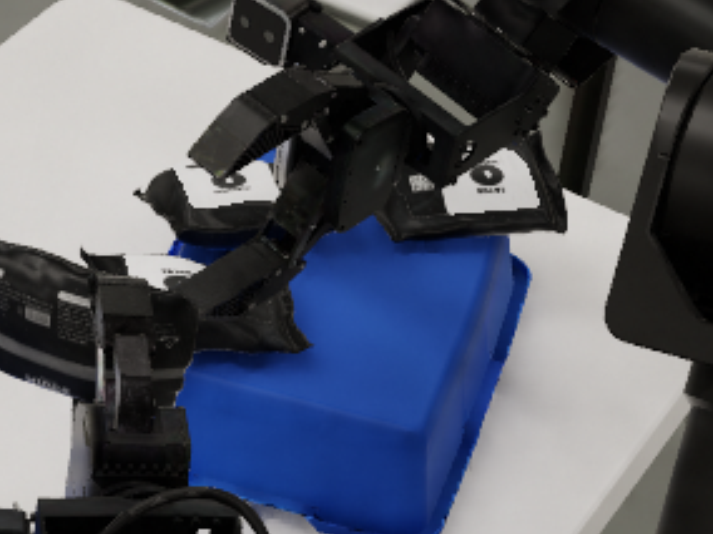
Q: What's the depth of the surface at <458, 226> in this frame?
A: I'd estimate 6.7 ft.
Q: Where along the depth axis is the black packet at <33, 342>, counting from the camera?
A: 5.3 ft.
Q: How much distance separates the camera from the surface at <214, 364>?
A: It's about 6.3 ft away.
